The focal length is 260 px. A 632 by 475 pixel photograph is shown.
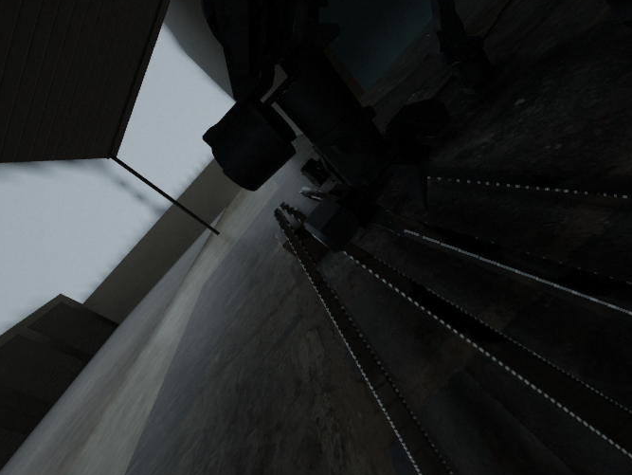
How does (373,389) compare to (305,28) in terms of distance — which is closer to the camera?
(305,28)

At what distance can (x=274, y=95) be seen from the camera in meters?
0.21

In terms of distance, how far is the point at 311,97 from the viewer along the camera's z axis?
202 mm

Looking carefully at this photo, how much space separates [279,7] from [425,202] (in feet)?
0.76

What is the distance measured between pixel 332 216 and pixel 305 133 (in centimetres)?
8.0

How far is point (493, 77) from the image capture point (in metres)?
0.58

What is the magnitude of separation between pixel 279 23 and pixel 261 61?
0.092ft

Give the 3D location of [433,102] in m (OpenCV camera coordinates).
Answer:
(0.118, -0.135, 0.245)

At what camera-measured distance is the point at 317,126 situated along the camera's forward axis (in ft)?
0.71

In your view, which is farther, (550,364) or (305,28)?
(305,28)

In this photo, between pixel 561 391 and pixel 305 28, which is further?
pixel 305 28

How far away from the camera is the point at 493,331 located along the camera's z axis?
202 millimetres

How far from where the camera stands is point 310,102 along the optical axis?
205 millimetres

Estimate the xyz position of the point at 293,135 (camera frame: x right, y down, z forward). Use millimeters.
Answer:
(-19, -95, 236)

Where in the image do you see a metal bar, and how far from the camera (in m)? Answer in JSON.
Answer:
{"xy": [626, 301], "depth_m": 0.154}

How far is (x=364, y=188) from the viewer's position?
0.26m

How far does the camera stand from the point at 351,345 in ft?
0.97

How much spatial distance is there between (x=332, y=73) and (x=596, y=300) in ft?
0.83
